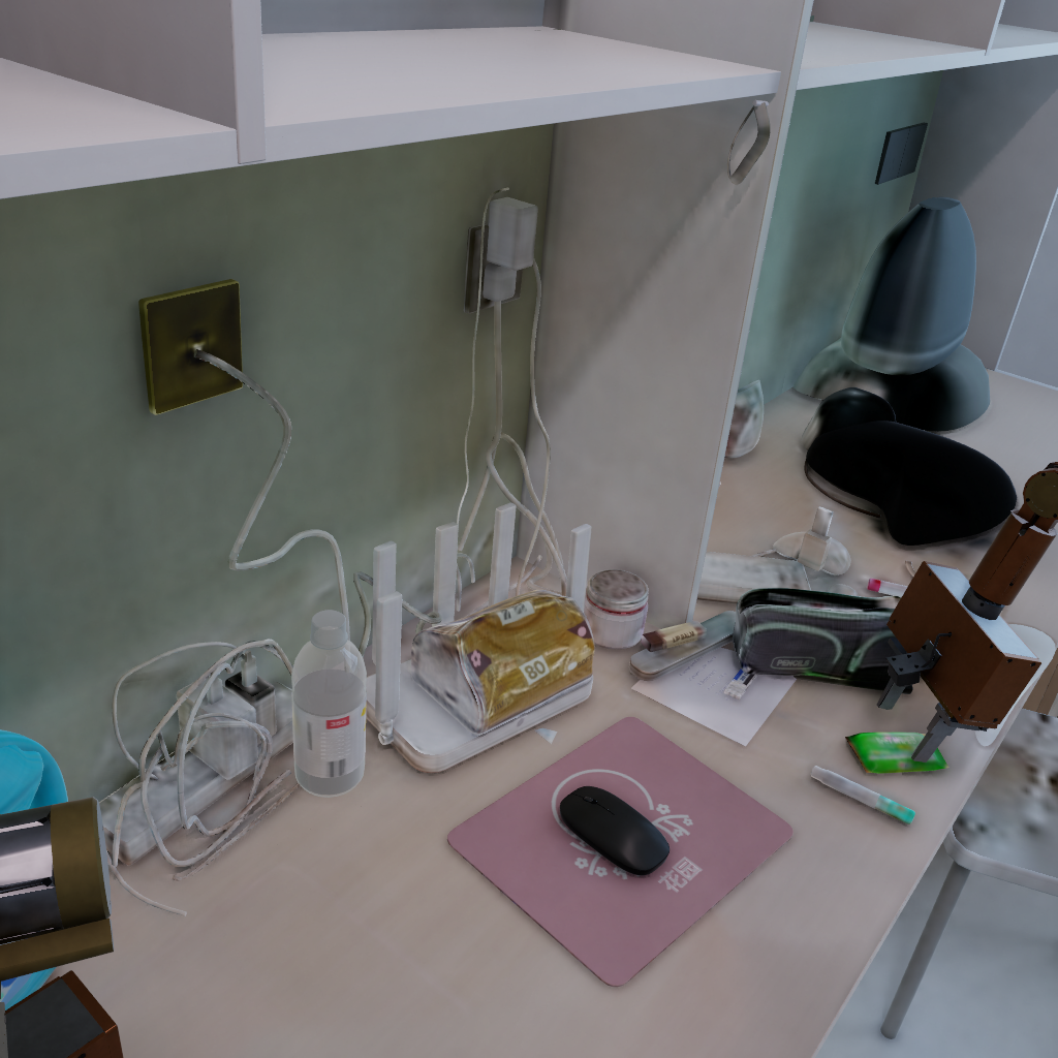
<question>longest dimension the dark blue tapered block
In m, please.</question>
<answer>0.32 meters</answer>
<question>I want to know how far the white paper is from the camera. In m, please.</question>
<answer>1.20 meters</answer>
<question>Report the longest visible dimension of the black wireless mouse near <593, 819>. In m, please.</question>
<answer>0.11 meters</answer>
<question>How far away does the black wireless mouse near <593, 819> sit from the point where this was shot in m?</question>
<answer>0.97 meters</answer>
<question>What's the distance from my viewpoint to the dark blue tapered block in m?</question>
<answer>1.73 meters</answer>
